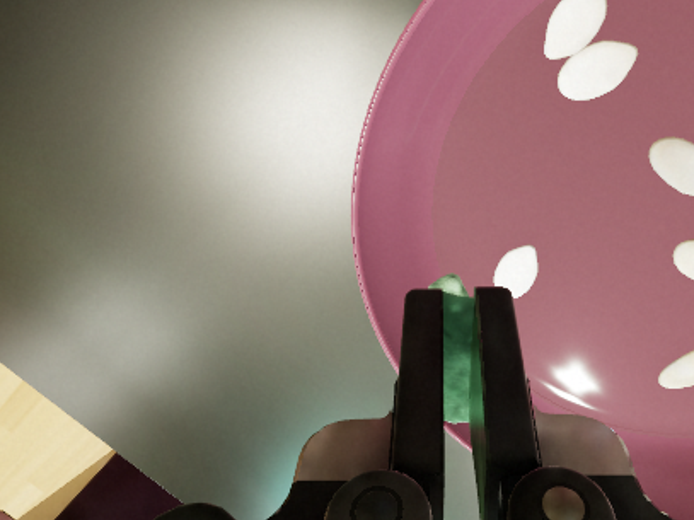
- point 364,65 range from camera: 15 centimeters.
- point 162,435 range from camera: 24 centimeters.
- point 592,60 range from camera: 12 centimeters.
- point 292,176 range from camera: 17 centimeters.
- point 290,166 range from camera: 17 centimeters.
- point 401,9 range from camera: 14 centimeters.
